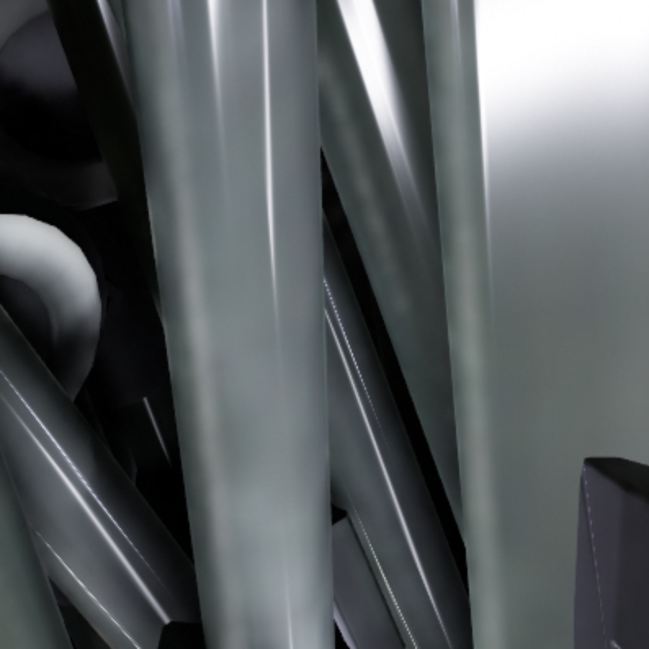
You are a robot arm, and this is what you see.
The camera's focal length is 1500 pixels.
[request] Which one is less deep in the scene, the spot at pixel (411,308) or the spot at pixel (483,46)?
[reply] spot at pixel (483,46)
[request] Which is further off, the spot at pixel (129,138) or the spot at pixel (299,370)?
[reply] spot at pixel (129,138)
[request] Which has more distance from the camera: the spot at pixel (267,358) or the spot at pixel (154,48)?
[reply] spot at pixel (267,358)
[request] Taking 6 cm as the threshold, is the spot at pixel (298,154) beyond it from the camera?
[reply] Yes
